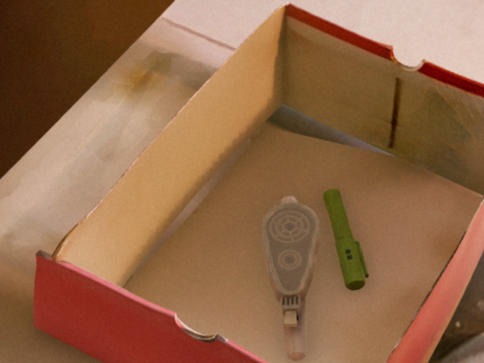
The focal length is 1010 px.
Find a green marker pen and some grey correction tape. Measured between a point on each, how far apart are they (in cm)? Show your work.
Green marker pen: at (337, 218), depth ≈ 73.7 cm
Grey correction tape: at (289, 282), depth ≈ 67.8 cm
Offset in the image plane ≈ 5.3 cm
Depth offset = 73.7 - 67.8 = 5.9 cm
Distance = √(offset in the image plane² + depth offset²) = √(5.3² + 5.9²) = 7.9 cm
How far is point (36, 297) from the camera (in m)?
0.647
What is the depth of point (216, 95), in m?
0.716
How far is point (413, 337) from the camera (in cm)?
60.6
